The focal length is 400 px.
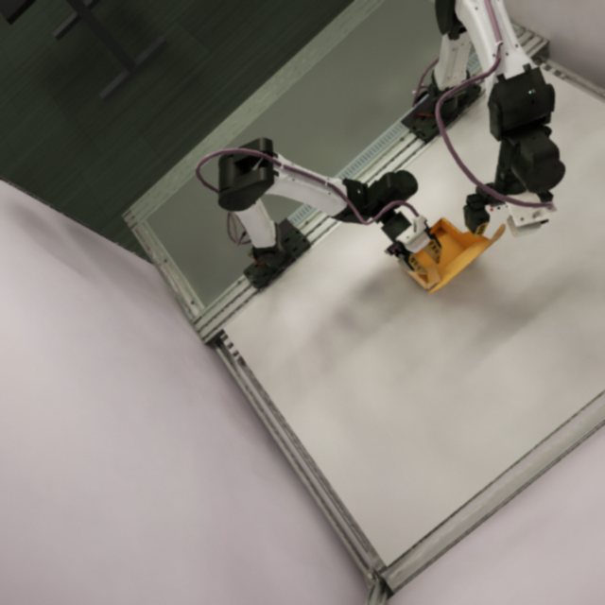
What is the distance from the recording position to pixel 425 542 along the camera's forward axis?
2.804 feet

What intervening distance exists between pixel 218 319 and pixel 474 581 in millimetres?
825

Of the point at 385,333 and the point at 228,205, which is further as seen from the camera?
the point at 385,333

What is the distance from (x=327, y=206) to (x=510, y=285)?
471 mm

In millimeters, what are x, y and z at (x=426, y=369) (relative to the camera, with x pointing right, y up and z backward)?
(289, -155, -932)

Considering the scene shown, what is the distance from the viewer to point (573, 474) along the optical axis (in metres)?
0.700

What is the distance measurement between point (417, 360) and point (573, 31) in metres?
0.908

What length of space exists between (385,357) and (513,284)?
0.340 m

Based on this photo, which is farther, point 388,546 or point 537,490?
point 388,546

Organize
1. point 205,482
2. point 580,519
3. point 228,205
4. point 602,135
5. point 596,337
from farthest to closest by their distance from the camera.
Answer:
point 602,135
point 596,337
point 228,205
point 205,482
point 580,519

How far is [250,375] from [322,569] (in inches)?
19.91

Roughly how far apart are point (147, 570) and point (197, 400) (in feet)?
1.360

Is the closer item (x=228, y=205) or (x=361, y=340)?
(x=228, y=205)

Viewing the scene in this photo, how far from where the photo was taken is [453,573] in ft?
2.301

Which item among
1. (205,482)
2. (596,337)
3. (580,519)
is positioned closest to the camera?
(580,519)

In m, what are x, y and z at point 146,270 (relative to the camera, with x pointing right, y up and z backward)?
(-0.461, 0.094, -1.187)

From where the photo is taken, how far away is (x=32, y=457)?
16.94 inches

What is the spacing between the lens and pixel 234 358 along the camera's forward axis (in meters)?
1.114

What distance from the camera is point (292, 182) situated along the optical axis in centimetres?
74.1

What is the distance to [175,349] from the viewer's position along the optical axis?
0.946 m

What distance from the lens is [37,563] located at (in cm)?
35.7

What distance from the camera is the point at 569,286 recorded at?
34.91 inches

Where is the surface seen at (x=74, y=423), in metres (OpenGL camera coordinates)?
(-0.294, -0.155, -0.515)
